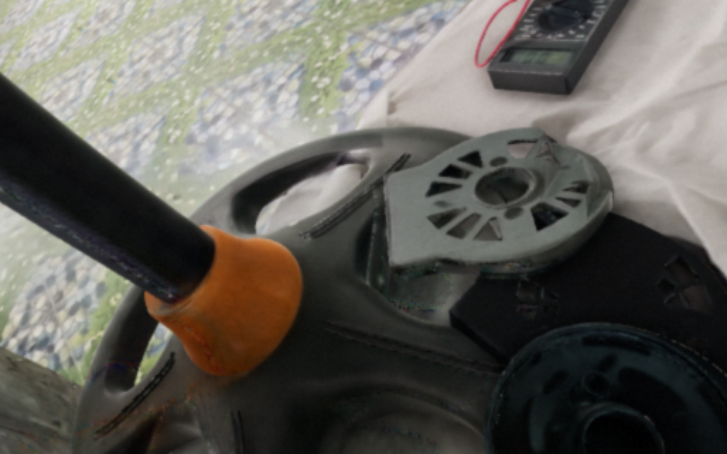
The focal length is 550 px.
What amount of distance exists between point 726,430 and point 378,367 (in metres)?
0.173

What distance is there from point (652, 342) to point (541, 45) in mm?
260

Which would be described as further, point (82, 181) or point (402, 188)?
point (402, 188)

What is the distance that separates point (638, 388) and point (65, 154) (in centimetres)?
28.6

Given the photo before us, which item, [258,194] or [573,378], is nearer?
[573,378]

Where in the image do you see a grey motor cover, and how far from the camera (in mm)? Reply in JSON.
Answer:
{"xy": [566, 235], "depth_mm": 315}

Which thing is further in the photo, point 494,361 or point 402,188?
point 402,188

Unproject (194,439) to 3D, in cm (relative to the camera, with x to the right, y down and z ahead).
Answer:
(-12.7, 16.0, 41.2)

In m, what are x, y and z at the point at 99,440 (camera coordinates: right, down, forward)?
(-0.200, 0.162, 0.415)

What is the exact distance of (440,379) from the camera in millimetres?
313

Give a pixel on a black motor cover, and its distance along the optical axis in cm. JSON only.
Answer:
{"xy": [596, 282], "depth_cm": 30.9}

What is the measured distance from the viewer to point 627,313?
0.296 meters

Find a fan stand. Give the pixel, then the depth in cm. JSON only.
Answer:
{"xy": [317, 310], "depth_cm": 33.7}

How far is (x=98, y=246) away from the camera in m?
0.265

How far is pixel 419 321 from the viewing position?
0.335 meters

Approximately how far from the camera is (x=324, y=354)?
32.6 cm

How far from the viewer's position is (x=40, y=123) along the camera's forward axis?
0.761 ft

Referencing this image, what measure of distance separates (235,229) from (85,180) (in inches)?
8.62

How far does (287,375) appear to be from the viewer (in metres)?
0.323

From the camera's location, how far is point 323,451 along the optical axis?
13.49 inches
